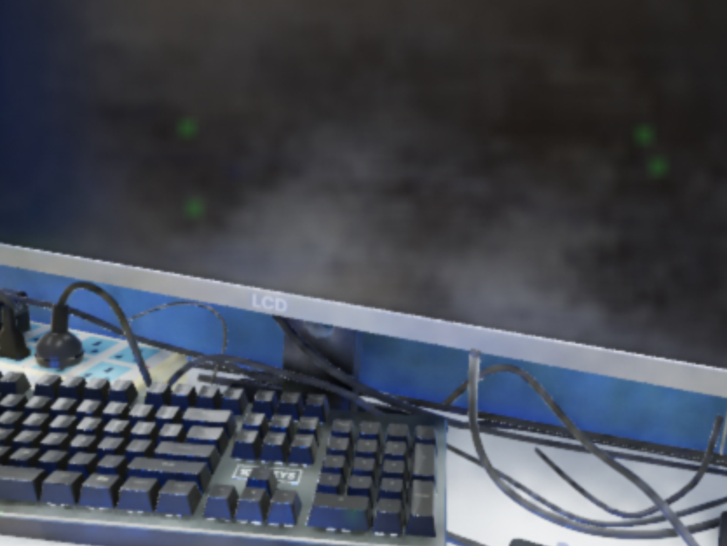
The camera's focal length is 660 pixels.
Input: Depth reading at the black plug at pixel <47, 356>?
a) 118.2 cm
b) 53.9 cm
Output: b
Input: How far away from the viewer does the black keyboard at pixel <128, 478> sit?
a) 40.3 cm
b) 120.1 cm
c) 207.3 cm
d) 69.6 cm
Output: a
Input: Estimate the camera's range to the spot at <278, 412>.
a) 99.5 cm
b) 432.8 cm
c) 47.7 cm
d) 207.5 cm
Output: c
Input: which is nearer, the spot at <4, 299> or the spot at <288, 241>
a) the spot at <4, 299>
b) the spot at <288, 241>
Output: b
